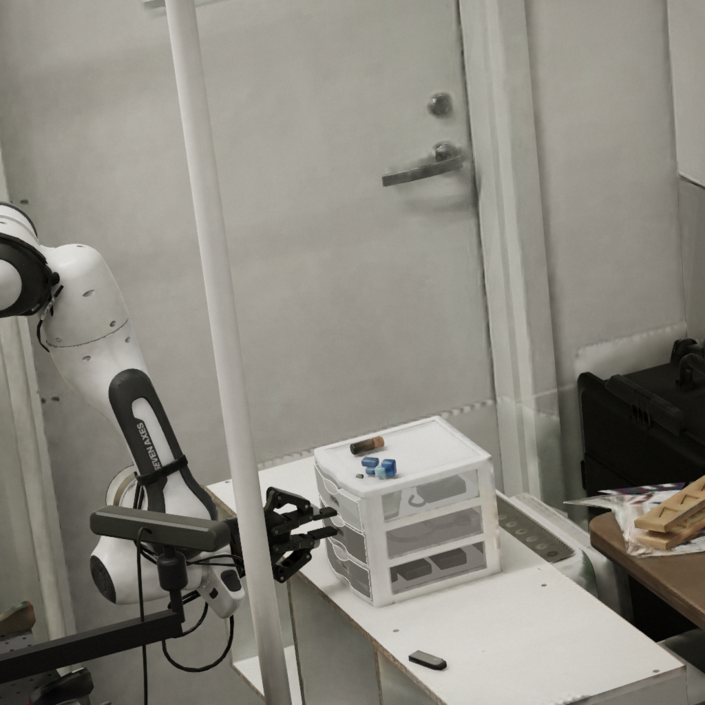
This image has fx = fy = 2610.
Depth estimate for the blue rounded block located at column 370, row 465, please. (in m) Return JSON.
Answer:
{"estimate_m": 3.5}
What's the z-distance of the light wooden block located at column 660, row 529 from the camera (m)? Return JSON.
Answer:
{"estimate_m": 3.8}
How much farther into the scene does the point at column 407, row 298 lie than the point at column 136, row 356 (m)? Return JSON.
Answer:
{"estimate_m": 1.5}
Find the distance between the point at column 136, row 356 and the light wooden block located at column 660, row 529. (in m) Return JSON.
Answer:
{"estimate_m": 0.9}
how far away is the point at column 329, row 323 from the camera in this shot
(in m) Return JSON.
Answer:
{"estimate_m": 4.7}
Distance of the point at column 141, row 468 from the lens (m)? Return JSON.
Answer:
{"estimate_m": 3.3}
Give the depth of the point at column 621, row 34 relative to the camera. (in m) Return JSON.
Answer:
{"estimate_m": 4.7}
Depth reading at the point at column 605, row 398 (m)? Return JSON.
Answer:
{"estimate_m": 4.7}
